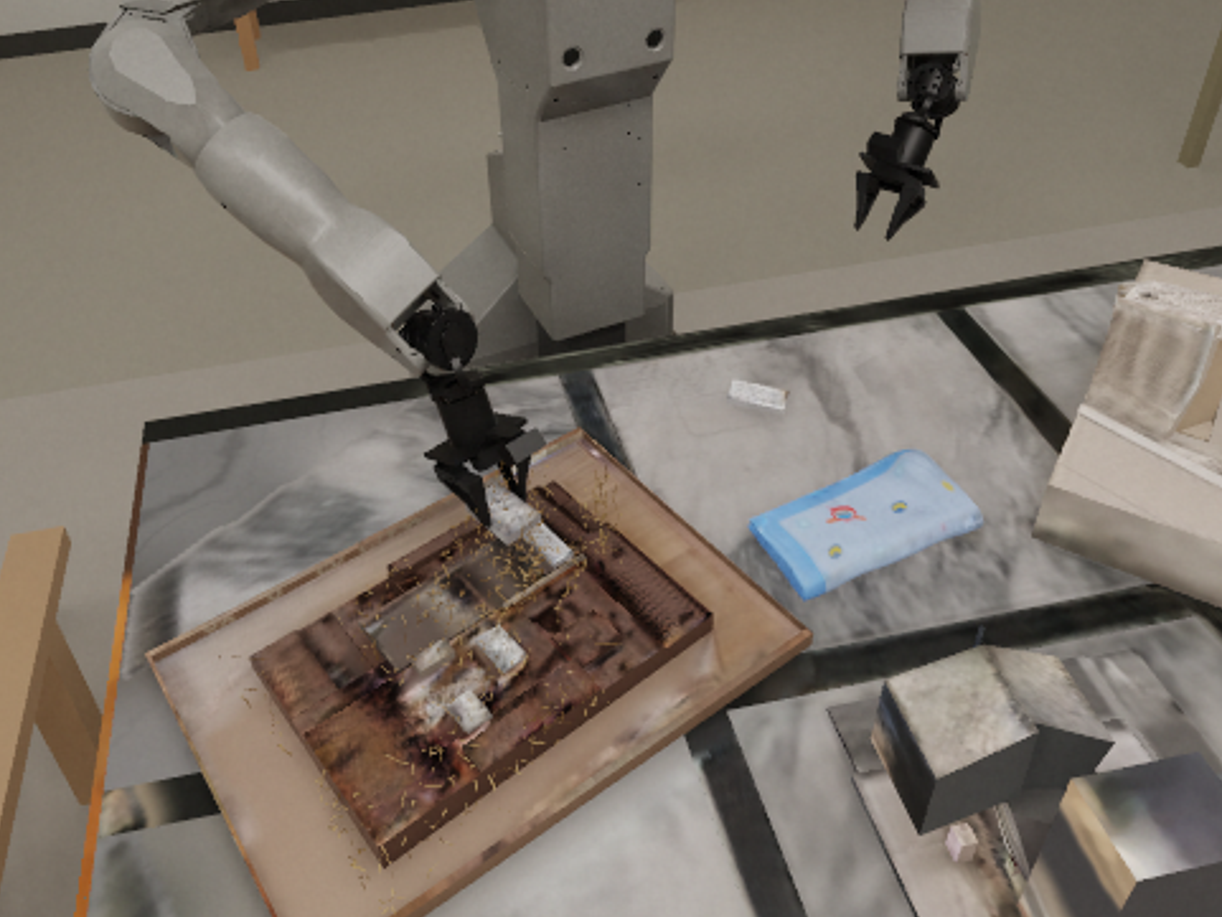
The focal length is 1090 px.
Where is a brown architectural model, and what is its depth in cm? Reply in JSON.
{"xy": [359, 666], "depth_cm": 119.6}
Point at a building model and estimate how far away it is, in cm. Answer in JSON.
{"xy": [1055, 885], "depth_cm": 89.6}
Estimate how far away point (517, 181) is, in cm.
165.2
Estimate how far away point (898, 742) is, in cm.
94.9
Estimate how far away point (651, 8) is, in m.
1.404
